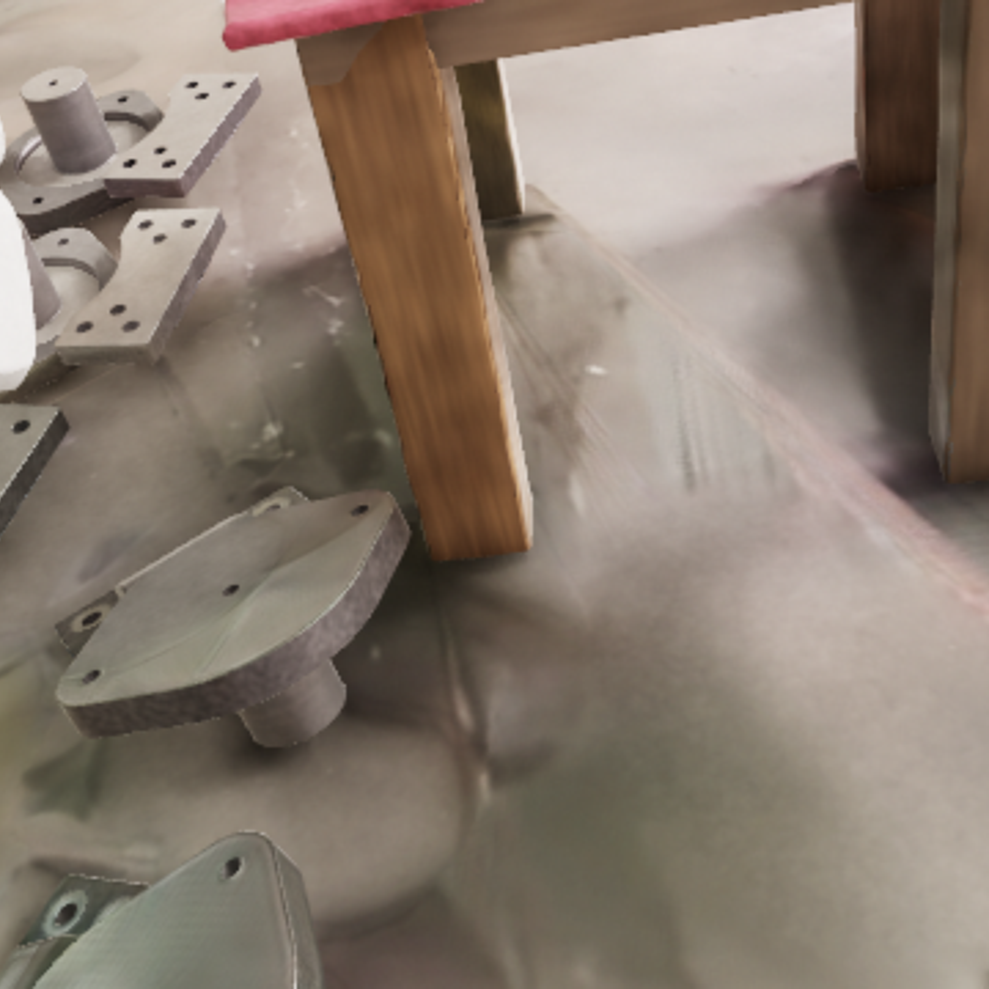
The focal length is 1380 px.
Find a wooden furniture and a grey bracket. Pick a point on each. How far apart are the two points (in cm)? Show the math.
Wooden furniture: at (954, 64), depth ≈ 58.0 cm
Grey bracket: at (259, 600), depth ≈ 62.0 cm
Gap across the image ≈ 37.7 cm
Depth gap = 62.0 - 58.0 = 4.0 cm
Total distance = √(gap across the image² + depth gap²) = √(37.7² + 4.0²) = 37.9 cm
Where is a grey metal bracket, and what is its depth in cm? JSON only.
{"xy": [146, 152], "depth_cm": 101.2}
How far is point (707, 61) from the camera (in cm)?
107.2
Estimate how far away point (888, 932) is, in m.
0.562
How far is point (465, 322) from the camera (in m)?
0.637
